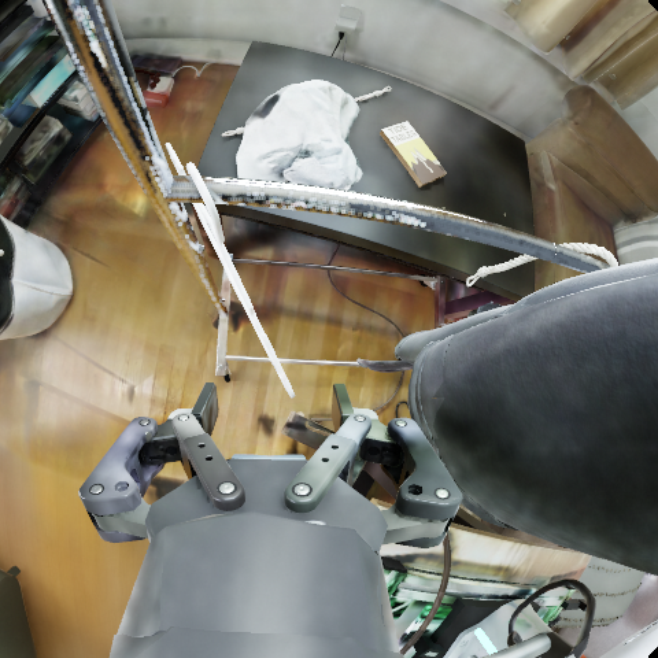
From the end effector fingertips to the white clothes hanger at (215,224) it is 14 cm.
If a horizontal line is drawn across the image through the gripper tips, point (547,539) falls below it.
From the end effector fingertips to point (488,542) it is 43 cm.
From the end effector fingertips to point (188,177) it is 17 cm.
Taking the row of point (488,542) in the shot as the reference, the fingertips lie above it.
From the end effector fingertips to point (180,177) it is 17 cm.
